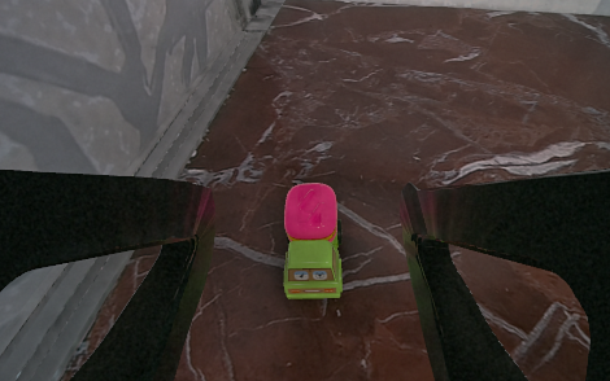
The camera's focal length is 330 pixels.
Has the point at (300, 109) got more than 0.6 m of space between it and the camera? Answer yes or no. No
What's the range from the camera to the point at (253, 149)? 0.232 m
How long would a straight line from the point at (552, 301) to the green toy car @ (308, 272) be? 0.118 m
closer one? the green toy car @ (308, 272) / the point at (252, 171) The green toy car @ (308, 272)
Where along the depth axis is the point at (330, 369), counting from the camera? 0.160 m
For this image, determine the depth of the point at (409, 80). 0.253 m
Estimate the camera's range to the point at (335, 376). 0.159 m
